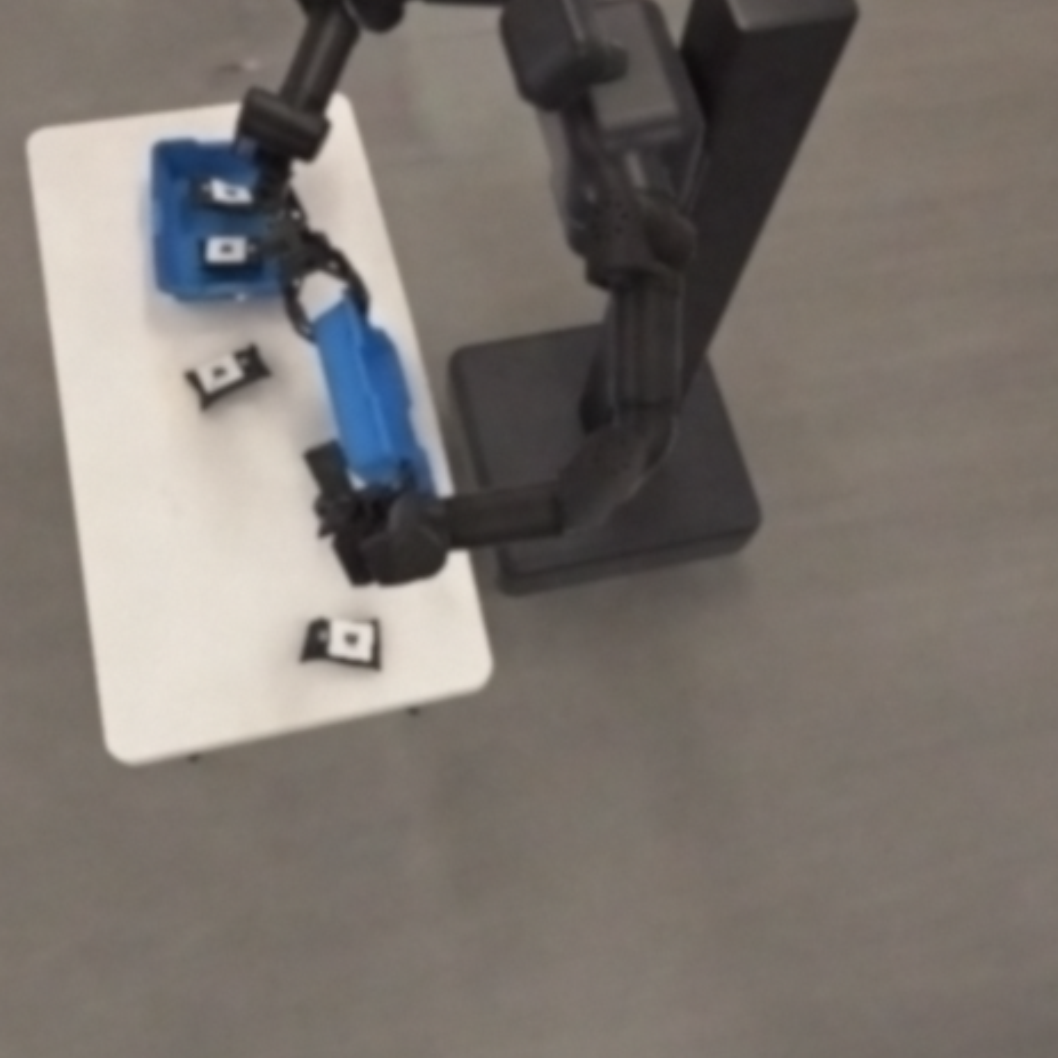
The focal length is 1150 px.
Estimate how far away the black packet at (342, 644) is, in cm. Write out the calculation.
Actual size: about 11.9 cm
Opposite edges: (304, 644), (381, 644)
Apparent size = 381 - 304 = 77 px
Distance from the camera = focal length * actual size / apparent size = 1150 * 11.9 / 77 = 177.7 cm
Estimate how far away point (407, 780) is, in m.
2.48
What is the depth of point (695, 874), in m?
2.45
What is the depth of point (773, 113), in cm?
152.6
